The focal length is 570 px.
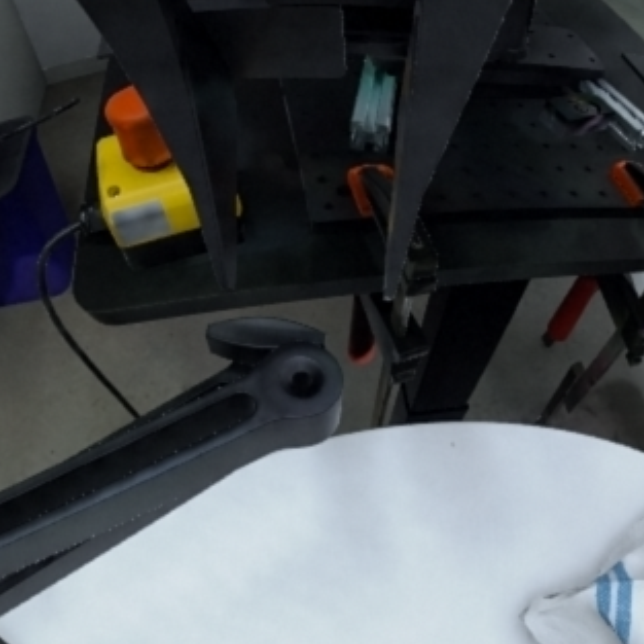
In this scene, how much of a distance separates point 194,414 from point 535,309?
1.31 m

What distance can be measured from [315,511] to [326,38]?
1.007 ft

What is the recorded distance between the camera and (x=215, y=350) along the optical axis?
0.18 meters

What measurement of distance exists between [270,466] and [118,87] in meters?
0.36

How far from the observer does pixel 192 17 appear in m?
0.14

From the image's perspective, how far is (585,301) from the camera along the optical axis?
0.47 m

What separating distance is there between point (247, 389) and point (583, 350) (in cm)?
129.4

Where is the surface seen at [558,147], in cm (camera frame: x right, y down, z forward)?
(18.3, -13.7, 39.9)

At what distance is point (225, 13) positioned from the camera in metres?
0.15

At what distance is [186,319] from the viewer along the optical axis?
1.30m

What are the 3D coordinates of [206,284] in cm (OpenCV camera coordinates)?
(-7.0, -2.3, 33.9)

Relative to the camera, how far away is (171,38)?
0.406ft

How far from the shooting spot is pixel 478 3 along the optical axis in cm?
10.9

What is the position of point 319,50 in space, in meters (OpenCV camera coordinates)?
(0.002, -0.089, 0.171)

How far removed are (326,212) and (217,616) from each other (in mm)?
274

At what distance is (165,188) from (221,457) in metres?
0.20

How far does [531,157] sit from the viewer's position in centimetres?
39.1

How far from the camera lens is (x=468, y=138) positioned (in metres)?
0.40
